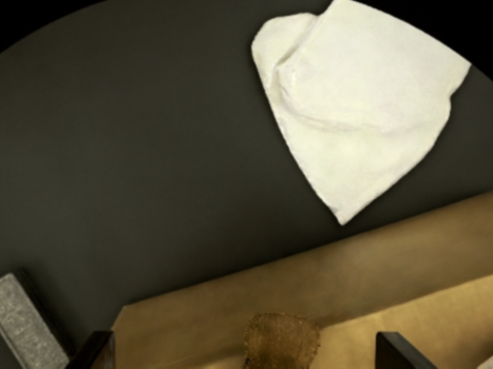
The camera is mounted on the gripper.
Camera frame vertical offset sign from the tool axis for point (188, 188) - up
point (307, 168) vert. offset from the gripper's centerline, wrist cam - up: 2.1 inches
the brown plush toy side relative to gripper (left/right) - right
